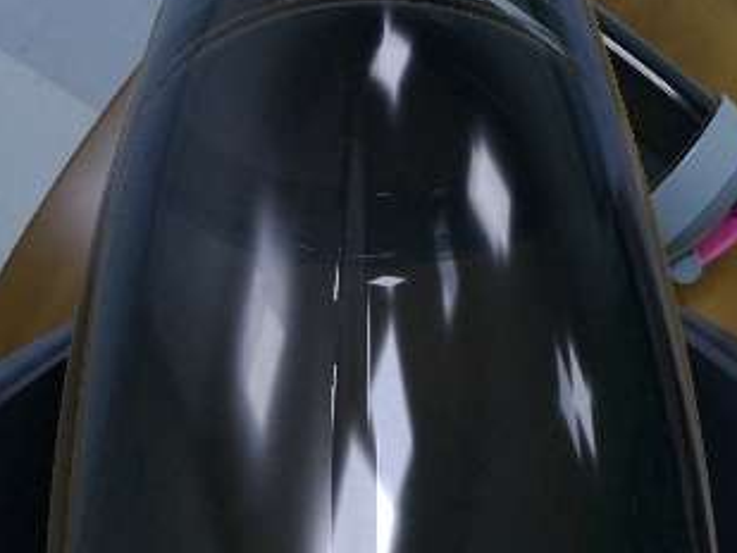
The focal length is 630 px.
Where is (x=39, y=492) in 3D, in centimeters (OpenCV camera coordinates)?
(-3.8, 2.4, 6.3)

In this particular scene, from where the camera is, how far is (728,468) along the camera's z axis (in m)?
0.059

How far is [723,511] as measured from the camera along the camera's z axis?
59 mm

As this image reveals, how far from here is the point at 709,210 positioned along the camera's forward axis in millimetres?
225

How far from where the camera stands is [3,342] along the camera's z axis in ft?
0.887

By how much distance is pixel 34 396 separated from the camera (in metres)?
0.065

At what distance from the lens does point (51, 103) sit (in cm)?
54.5

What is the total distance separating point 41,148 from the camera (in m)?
0.538

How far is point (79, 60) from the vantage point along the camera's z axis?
0.902 metres

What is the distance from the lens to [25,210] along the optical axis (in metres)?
0.529
